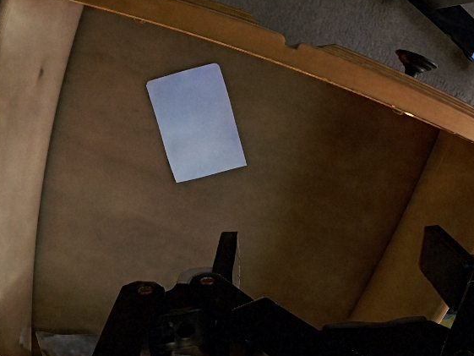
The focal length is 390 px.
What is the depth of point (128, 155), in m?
0.307
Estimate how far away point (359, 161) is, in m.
0.316
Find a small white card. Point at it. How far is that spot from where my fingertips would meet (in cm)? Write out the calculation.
Where the fingertips would meet: pixel (330, 239), depth ≈ 17.1 cm
Small white card: pixel (206, 109), depth ≈ 29.8 cm
Forward = object depth - fingertip depth = 29.8 - 17.1 = 12.7 cm
Right of the fingertips ≈ -7.5 cm
Down from the fingertips ≈ -7.7 cm
Distance = √(forward² + right² + down²) = √(12.7² + (-7.5)² + (-7.7)²) = 16.6 cm
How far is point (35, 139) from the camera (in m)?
0.270
